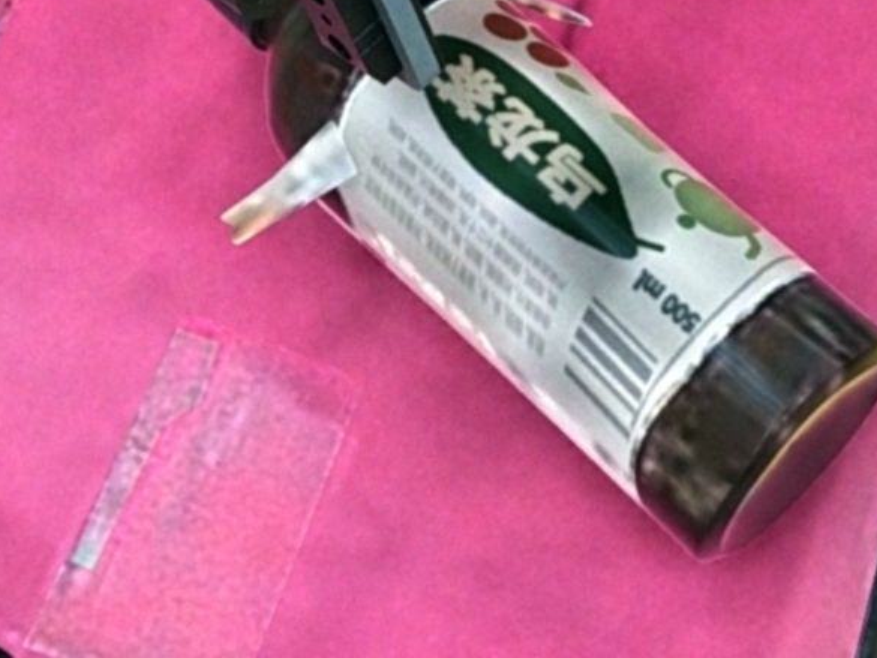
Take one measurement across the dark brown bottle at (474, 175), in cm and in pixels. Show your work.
Actual span ≈ 16.9 cm
Endpoints: (258, 27), (853, 434)
Span in pixels = √((853 - 258)² + (434 - 27)²) = 721 px
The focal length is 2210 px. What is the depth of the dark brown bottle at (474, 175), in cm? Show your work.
Depth = focal length × actual span / span in pixels = 2210 × 16.9 / 721 = 51.8 cm
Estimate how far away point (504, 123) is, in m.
0.49
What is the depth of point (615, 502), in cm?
52.1
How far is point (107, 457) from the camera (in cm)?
53.2
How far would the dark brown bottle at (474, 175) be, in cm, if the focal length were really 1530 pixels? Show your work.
Depth = focal length × actual span / span in pixels = 1530 × 16.9 / 721 = 35.9 cm
